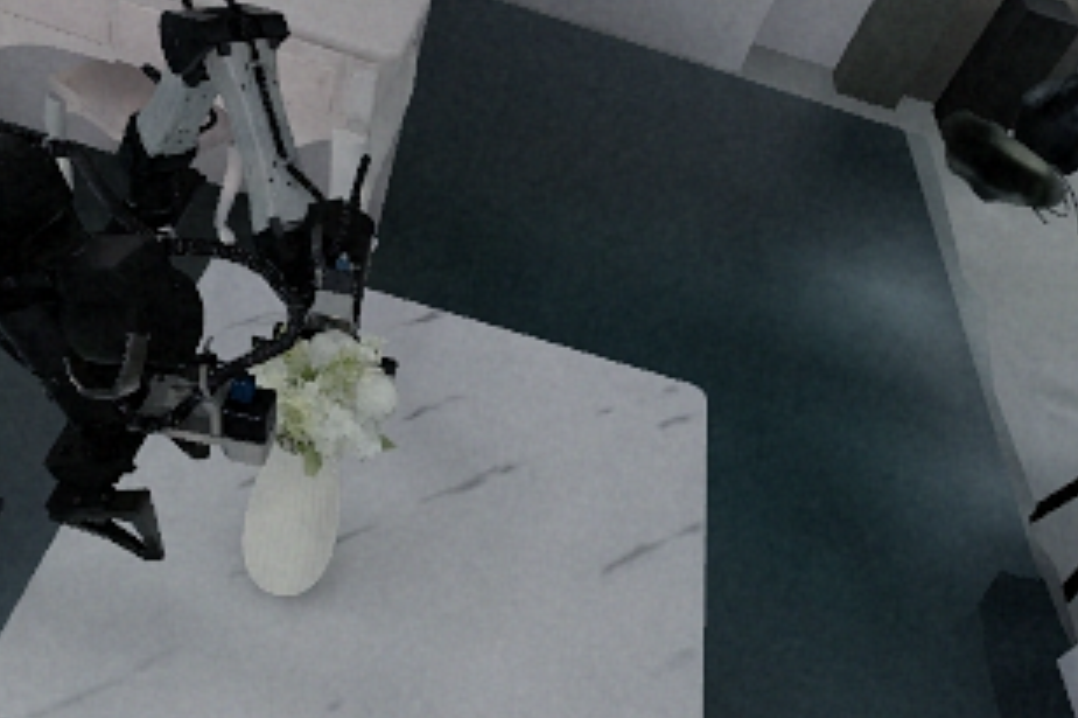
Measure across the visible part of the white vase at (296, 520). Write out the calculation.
Real size ≈ 8.6 cm
Edges: (248, 508), (335, 530)
Apparent size = √((335 - 248)² + (530 - 508)²) = 90 px
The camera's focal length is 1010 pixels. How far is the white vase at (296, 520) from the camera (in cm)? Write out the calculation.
Depth = focal length × real size / apparent size = 1010 × 8.6 / 90 = 96.5 cm
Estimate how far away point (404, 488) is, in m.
1.192
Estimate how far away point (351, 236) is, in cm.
93.9
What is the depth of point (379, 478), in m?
1.194
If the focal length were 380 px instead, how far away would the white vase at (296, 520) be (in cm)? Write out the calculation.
Depth = focal length × real size / apparent size = 380 × 8.6 / 90 = 36.3 cm
